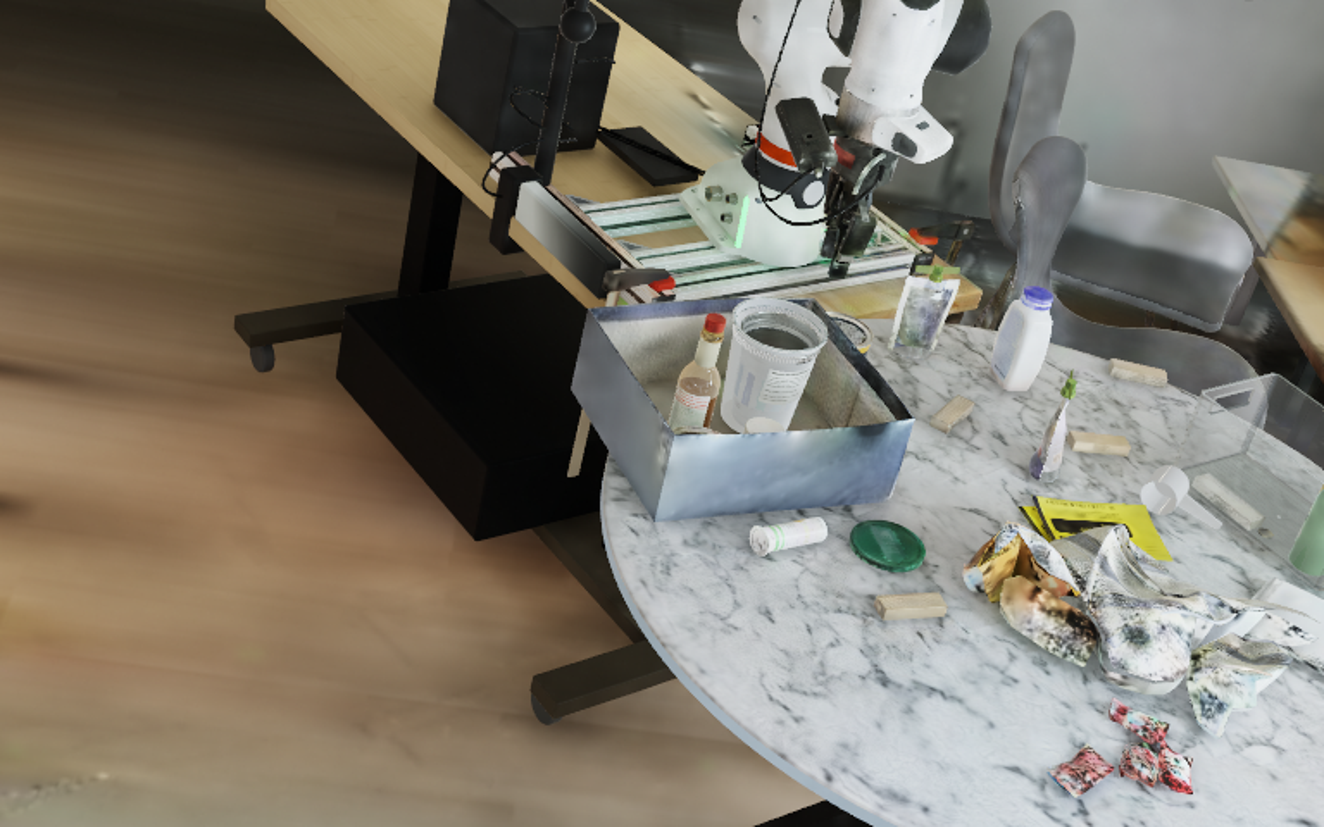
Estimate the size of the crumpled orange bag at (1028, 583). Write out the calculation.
Actual size ≈ 15.9 cm
Edge pixels: (984, 543), (1095, 644)
Apparent size = √((1095 − 984)² + (644 − 543)²) = 150 px
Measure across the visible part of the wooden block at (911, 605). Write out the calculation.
Actual size ≈ 8.0 cm
Edge pixels: (875, 608), (946, 604)
Apparent size = √((946 − 875)² + (608 − 604)²) = 71 px
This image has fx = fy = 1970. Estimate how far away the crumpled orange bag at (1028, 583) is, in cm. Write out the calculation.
Depth = focal length × actual size ÷ apparent size = 1970 × 15.9 ÷ 150 = 208.8 cm
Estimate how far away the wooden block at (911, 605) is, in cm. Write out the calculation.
Depth = focal length × actual size ÷ apparent size = 1970 × 8.0 ÷ 71 = 222.0 cm
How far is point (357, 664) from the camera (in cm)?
300.1
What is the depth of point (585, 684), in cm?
290.9
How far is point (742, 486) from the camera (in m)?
2.196
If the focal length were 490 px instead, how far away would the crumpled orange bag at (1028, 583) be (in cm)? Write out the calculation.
Depth = focal length × actual size ÷ apparent size = 490 × 15.9 ÷ 150 = 51.9 cm
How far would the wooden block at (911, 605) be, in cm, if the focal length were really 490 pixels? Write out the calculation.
Depth = focal length × actual size ÷ apparent size = 490 × 8.0 ÷ 71 = 55.2 cm
